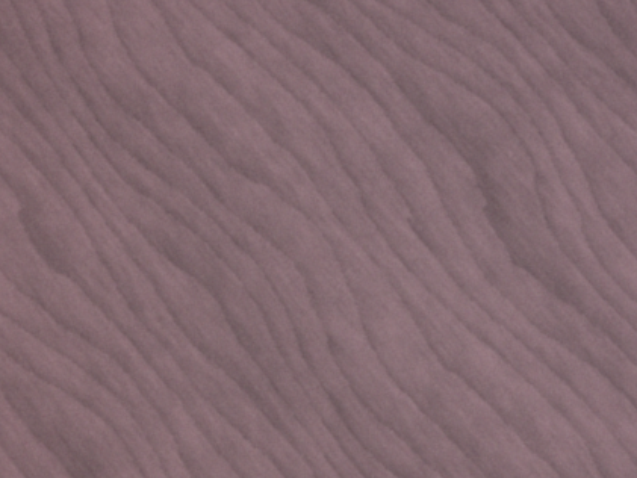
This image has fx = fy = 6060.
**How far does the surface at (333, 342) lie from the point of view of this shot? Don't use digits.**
eight hundred sixty millimetres

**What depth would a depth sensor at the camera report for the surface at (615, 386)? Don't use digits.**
eight hundred sixty millimetres

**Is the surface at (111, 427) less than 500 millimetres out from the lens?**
no

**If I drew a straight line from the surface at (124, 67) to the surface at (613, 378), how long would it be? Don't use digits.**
eighty-eight millimetres

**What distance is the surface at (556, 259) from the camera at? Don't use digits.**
eight hundred seventy-two millimetres

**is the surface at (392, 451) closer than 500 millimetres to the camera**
no

